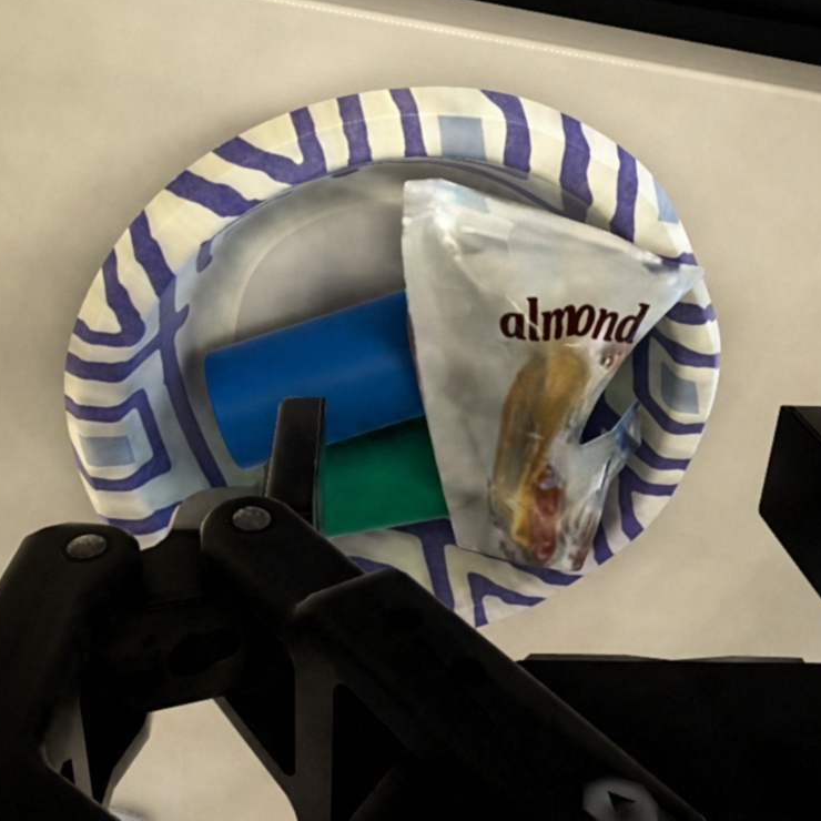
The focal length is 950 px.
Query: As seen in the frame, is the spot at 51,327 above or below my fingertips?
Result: The spot at 51,327 appears above the fingertips in the frame.
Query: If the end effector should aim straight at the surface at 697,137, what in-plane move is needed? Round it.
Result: 2 inches right, then 2 inches up.
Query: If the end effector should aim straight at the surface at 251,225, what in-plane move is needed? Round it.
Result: 2 inches left, then 1 inch up.
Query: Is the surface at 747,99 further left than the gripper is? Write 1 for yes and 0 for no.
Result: 0
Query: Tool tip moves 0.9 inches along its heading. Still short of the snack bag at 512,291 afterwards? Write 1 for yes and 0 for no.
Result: 1
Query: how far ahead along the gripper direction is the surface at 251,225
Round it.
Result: About 3 inches.
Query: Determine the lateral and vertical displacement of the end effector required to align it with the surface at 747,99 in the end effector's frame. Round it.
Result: The gripper should go 2 inches right and 2 inches up.
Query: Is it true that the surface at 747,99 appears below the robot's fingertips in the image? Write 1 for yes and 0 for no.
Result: 0.
